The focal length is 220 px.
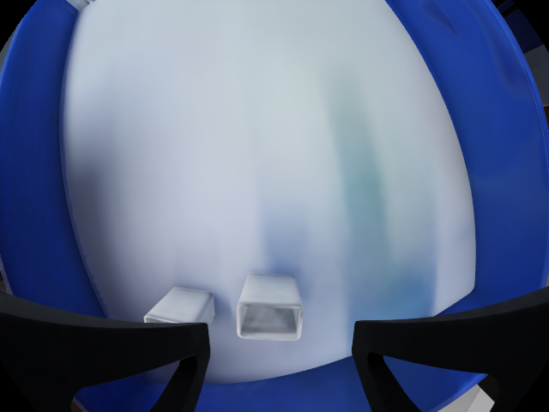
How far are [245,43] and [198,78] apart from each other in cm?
4.6

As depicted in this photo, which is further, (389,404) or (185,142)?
(185,142)

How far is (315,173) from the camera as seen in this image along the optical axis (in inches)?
5.53

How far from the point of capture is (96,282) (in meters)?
0.148

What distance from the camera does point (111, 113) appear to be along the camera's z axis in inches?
5.40

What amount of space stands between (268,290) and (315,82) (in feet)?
0.464

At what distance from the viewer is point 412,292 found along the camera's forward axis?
147 mm

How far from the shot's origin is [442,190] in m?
0.141

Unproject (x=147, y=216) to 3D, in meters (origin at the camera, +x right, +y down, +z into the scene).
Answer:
(-0.096, 0.008, 0.143)

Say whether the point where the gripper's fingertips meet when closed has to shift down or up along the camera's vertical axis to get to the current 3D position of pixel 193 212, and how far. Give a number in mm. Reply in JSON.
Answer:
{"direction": "up", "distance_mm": 44}

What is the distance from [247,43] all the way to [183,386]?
0.653 ft

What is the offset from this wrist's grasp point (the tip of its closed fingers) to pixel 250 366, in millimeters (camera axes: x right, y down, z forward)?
(-24, 92, 86)

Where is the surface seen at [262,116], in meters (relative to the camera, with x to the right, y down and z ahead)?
(-0.008, -0.061, 0.138)

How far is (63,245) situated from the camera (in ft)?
0.424

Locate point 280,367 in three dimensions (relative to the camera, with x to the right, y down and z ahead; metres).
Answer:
(0.005, 0.141, 0.152)

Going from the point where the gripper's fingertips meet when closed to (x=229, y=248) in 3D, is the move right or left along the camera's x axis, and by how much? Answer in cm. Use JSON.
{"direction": "left", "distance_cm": 3.4}

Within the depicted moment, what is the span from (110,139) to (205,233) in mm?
117

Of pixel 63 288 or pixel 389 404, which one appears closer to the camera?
pixel 389 404

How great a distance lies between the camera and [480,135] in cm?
11.2

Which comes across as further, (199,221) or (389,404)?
(199,221)

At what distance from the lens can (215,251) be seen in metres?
0.145

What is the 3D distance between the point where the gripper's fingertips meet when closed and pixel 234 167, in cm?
10.9

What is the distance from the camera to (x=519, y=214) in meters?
0.087

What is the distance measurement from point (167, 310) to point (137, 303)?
0.068 metres

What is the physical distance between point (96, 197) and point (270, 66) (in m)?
0.178
